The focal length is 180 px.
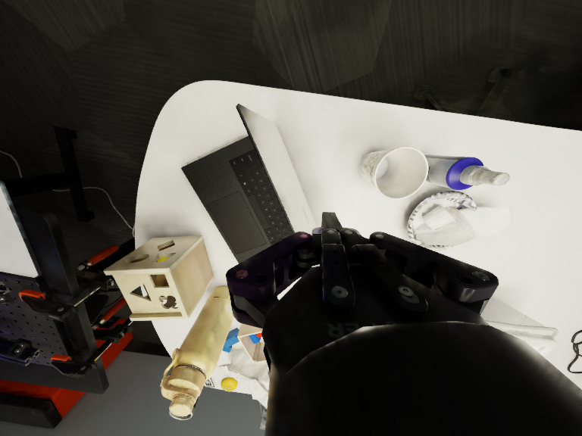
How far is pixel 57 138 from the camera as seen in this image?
1.039 metres

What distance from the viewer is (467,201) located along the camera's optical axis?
0.401 meters

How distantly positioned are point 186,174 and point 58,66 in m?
1.345

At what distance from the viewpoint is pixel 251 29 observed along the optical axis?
2.944ft

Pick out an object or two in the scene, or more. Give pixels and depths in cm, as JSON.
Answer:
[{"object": "laptop", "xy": [241, 178], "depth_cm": 41.8}, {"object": "crumpled white napkin", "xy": [452, 236], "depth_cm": 43.9}, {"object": "wooden shape sorter cube", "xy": [188, 269], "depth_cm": 42.3}, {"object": "paper cup", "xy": [405, 173], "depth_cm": 35.2}, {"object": "tan water bottle", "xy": [214, 336], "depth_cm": 41.9}]

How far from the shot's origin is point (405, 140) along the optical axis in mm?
393

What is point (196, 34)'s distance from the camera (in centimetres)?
91.1

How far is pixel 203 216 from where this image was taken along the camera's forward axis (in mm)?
472

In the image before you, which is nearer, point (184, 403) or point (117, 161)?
point (184, 403)

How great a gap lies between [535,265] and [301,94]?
29.55 inches

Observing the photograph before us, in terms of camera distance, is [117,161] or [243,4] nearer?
[243,4]

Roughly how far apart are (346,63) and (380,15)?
22.5cm

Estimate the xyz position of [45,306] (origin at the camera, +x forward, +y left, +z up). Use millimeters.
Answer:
(368, 493, -177)

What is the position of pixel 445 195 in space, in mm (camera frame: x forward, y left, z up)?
(398, -336, 48)

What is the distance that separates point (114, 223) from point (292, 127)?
5.211 feet

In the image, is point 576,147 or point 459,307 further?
point 576,147

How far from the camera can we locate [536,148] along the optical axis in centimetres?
39.1

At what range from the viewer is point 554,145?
388 mm
